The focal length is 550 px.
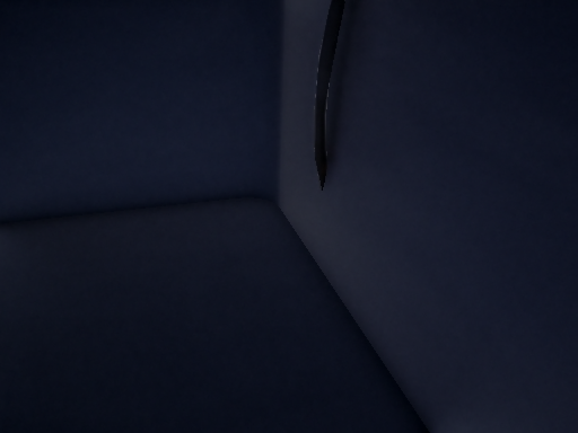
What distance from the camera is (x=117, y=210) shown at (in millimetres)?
392

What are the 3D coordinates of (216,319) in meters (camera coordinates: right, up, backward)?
(-0.035, -0.050, -0.267)

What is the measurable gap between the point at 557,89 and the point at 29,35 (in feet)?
1.091

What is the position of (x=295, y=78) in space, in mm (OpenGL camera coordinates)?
(4, 83, -327)

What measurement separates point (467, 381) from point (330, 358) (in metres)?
0.075

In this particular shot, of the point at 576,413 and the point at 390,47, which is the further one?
the point at 390,47

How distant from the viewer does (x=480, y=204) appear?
0.161 meters

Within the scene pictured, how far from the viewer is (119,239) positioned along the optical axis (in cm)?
35.1

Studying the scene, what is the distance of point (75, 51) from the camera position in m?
0.358

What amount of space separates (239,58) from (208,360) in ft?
0.696

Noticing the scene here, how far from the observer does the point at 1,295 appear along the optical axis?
0.988ft

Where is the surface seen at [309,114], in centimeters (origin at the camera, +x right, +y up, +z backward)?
(1.2, 5.7, -30.5)

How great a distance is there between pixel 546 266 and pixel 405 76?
0.092m

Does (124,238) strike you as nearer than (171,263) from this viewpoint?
No

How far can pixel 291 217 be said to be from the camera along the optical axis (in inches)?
13.74

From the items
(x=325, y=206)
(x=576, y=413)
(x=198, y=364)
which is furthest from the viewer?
(x=325, y=206)

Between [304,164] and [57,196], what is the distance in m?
0.185

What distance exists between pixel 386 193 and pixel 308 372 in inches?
3.19

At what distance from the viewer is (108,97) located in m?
0.369

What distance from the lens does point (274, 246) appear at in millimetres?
328

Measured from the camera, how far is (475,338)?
0.167m

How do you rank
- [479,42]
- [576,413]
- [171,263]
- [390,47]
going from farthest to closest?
1. [171,263]
2. [390,47]
3. [479,42]
4. [576,413]

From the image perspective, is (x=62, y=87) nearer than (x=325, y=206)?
No
